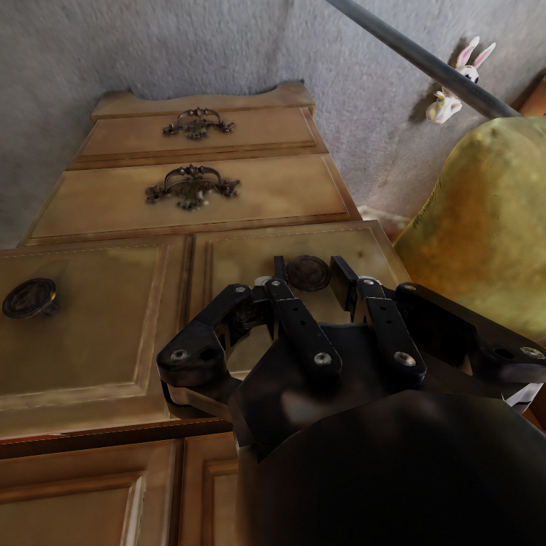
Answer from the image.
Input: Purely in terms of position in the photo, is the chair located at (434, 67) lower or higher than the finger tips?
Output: higher
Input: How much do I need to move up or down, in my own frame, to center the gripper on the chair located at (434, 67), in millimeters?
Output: 155 mm up
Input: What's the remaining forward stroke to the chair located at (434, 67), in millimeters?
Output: 181 mm
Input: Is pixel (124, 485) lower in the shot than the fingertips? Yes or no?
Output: yes
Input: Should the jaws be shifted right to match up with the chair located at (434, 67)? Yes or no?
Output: yes
